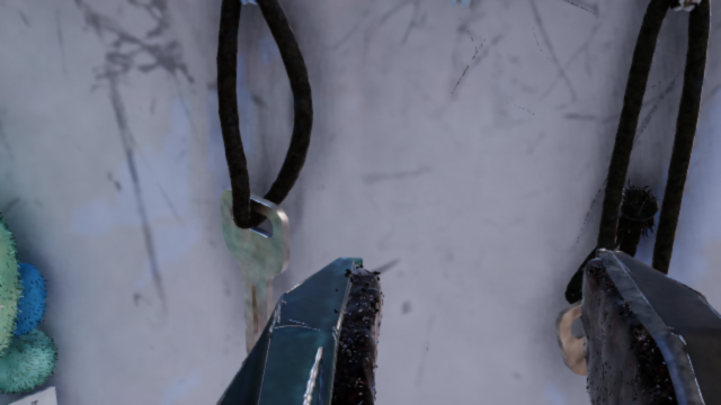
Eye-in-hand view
[INFO] depth excess of the key at 256,250 over point 702,330 (cm): 10.5
[INFO] point 69,284 distance from viewpoint (cm): 22.7
[INFO] camera depth of point 459,79 (cm): 19.0
